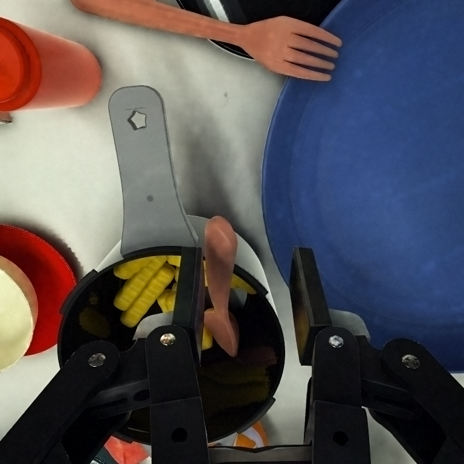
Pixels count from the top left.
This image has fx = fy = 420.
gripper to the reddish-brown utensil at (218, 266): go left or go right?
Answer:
left
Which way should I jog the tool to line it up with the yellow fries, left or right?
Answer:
left
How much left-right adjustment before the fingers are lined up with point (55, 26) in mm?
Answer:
105 left
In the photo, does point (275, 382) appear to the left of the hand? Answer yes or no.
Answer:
no
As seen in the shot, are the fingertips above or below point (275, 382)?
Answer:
above
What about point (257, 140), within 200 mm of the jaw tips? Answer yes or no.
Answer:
yes
